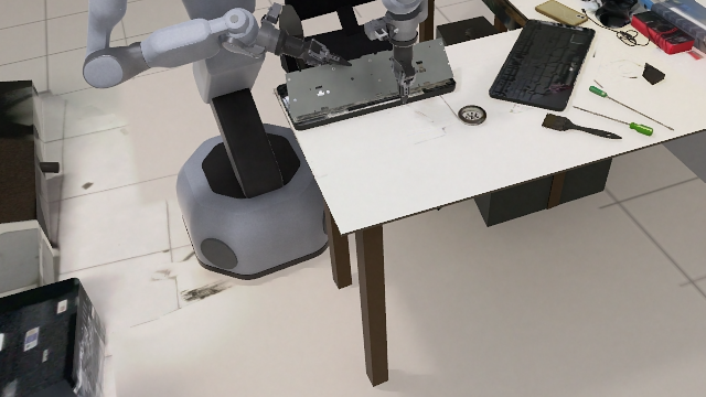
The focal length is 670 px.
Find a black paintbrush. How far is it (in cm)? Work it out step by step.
Position in the image: (564, 126)
Edges: (544, 120), (622, 138)
Size in pixels = sqrt((622 - 544)^2 + (138 - 120)^2) = 80 px
Real size: about 18.7 cm
Depth = focal length * real size / size in pixels = 670 * 18.7 / 80 = 156.6 cm
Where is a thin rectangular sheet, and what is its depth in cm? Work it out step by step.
Position in the image: (346, 89)
Edges: (337, 65), (346, 104)
Size in pixels = sqrt((346 - 337)^2 + (104 - 65)^2) = 40 px
Real size: about 10.8 cm
Depth = focal length * real size / size in pixels = 670 * 10.8 / 40 = 180.9 cm
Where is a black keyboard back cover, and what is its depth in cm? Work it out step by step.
Position in the image: (543, 77)
Edges: (510, 50), (577, 77)
Size in pixels = sqrt((577 - 510)^2 + (77 - 50)^2) = 72 px
Real size: about 21.0 cm
Depth = focal length * real size / size in pixels = 670 * 21.0 / 72 = 195.4 cm
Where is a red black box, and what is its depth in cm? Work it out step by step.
Position in the image: (655, 23)
Edges: (633, 14), (687, 50)
Size in pixels = sqrt((687 - 633)^2 + (50 - 14)^2) = 65 px
Real size: about 19.4 cm
Depth = focal length * real size / size in pixels = 670 * 19.4 / 65 = 200.0 cm
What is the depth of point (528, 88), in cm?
177.7
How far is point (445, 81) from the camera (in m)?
1.807
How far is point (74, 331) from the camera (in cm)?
188.4
